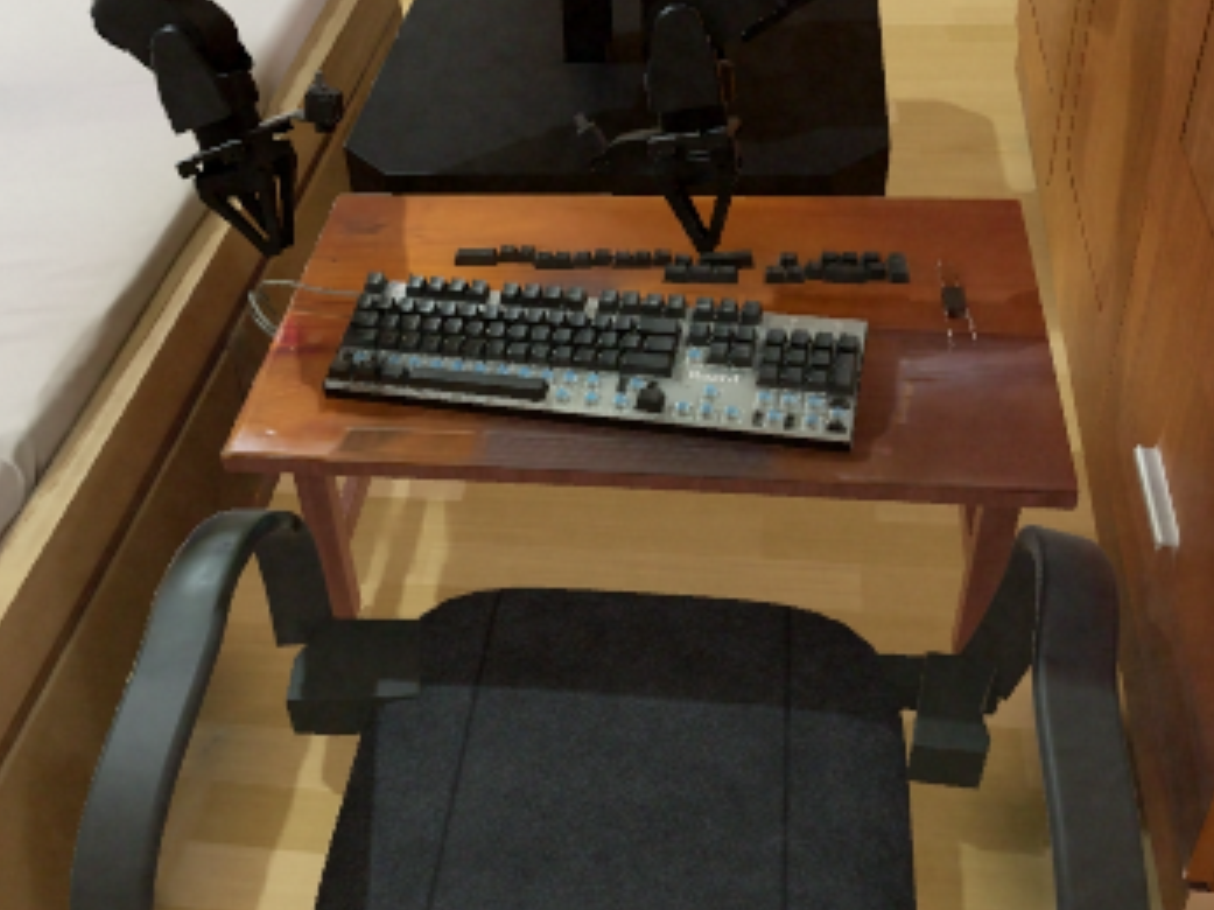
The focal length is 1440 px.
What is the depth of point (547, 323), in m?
1.22
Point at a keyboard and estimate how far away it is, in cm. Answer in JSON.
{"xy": [687, 334], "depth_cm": 120.6}
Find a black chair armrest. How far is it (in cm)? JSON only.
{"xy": [120, 792], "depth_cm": 95.9}
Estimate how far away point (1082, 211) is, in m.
1.44
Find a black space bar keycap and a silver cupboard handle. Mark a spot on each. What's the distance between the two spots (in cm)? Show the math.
Black space bar keycap: at (526, 386), depth ≈ 117.3 cm
Silver cupboard handle: at (1149, 488), depth ≈ 105.0 cm
Gap in the image plane ≈ 45.8 cm
Depth gap = 117.3 - 105.0 = 12.3 cm
Total distance = √(gap in the image plane² + depth gap²) = √(45.8² + 12.3²) = 47.4 cm
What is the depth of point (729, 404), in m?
1.15
